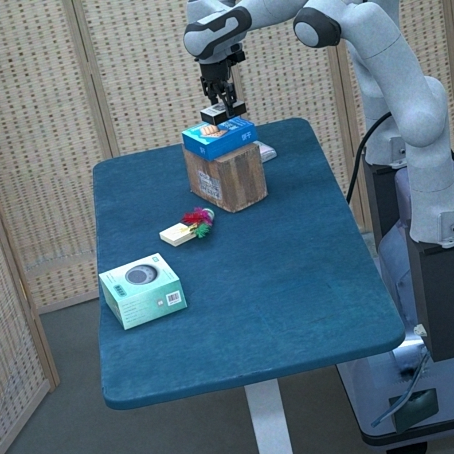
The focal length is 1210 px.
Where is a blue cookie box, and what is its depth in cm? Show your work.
Location: (240, 133)
Endpoints: (187, 150), (252, 122)
Size in the image = √((252 - 187)² + (150 - 122)²) = 71 px
Real size ≈ 20.0 cm
Distance from the camera = focal length · real size / size in the image = 1210 · 20.0 / 71 = 340.8 cm
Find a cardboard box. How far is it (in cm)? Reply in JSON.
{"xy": [237, 176], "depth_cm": 336.4}
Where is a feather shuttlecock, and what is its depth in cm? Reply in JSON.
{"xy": [204, 217], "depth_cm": 333.1}
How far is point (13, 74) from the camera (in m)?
4.174
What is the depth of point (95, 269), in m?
4.549
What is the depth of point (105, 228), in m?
3.466
